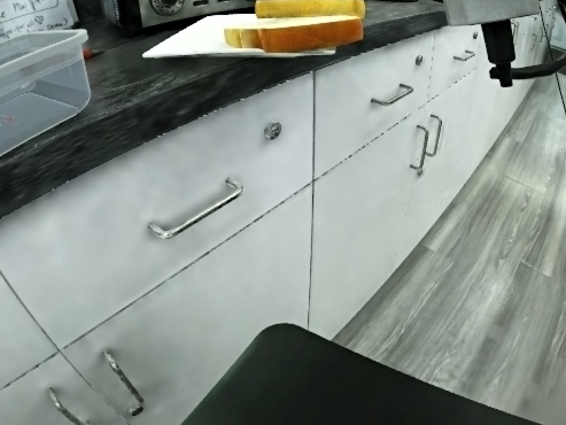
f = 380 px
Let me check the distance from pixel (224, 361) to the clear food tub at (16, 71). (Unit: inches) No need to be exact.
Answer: Approximately 20 inches.
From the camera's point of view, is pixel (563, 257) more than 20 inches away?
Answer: Yes.
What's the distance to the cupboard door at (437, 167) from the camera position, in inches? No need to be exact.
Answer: Approximately 40 inches.
